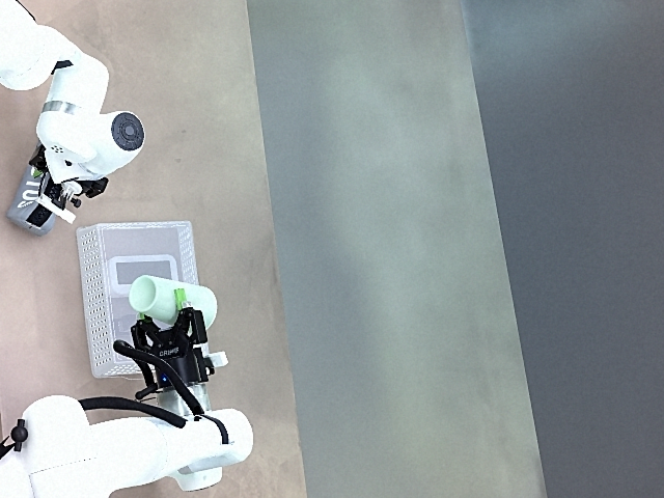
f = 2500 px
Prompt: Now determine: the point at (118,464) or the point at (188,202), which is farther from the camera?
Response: The point at (188,202).

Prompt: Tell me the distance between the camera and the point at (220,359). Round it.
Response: 4.5m.

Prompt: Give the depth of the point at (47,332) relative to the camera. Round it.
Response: 4.6m.

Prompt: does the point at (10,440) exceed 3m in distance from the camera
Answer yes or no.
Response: Yes.

